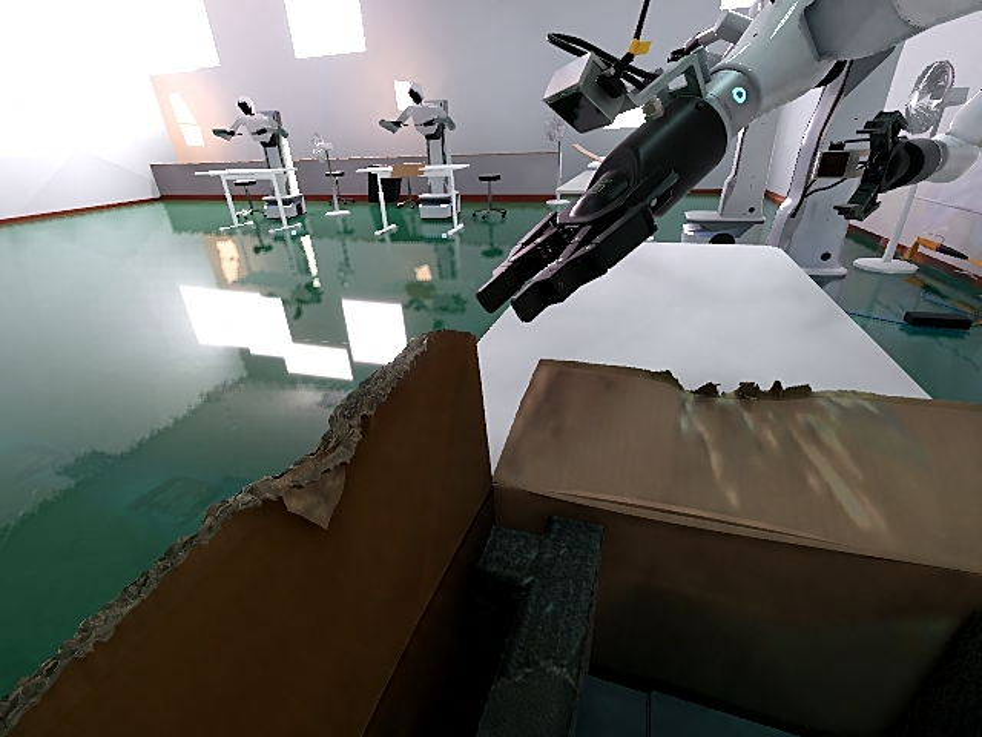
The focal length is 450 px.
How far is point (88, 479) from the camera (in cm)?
153.5
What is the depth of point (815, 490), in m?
0.311
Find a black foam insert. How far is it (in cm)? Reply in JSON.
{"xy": [523, 614], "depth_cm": 27.1}
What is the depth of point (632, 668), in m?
0.400
